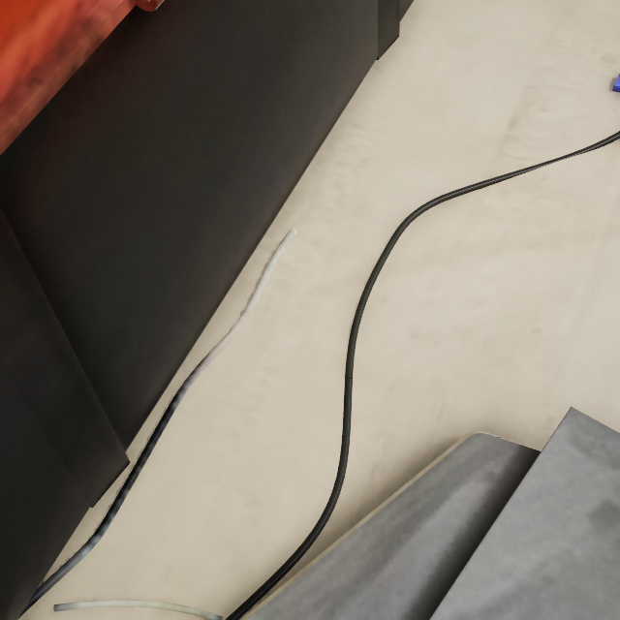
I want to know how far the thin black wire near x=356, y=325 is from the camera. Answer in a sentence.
The thin black wire near x=356, y=325 lies at roughly 34.7 cm from the camera.

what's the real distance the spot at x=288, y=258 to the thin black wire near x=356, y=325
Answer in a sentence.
Measured point to point, the spot at x=288, y=258 and the thin black wire near x=356, y=325 are 4.5 cm apart.

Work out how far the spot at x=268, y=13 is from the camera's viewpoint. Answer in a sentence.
The range from the camera to the spot at x=268, y=13 is 31.0 cm.

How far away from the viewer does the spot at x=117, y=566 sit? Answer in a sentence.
The camera's distance to the spot at x=117, y=566 comes out to 30.1 cm.

